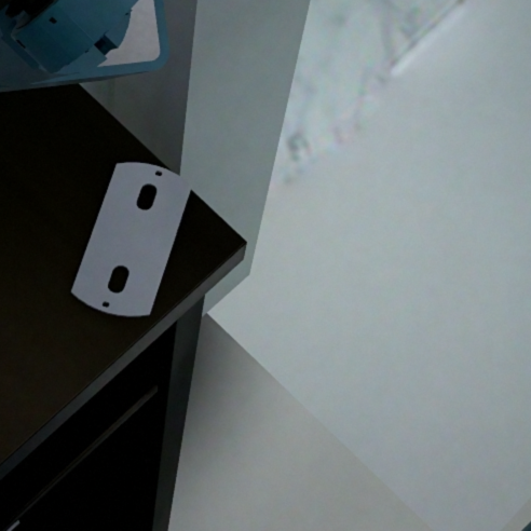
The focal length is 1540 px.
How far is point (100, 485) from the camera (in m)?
1.50
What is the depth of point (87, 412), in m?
1.04
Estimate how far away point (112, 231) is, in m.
0.82
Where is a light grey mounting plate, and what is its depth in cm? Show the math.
Pixel: (111, 244)
Edge pixels: (94, 227), (170, 252)
Apparent size = √((170 − 94)² + (252 − 227)²) = 80 px
Actual size ≈ 4.3 cm
Distance = focal length × actual size ÷ apparent size = 1540 × 4.3 ÷ 80 = 82.8 cm
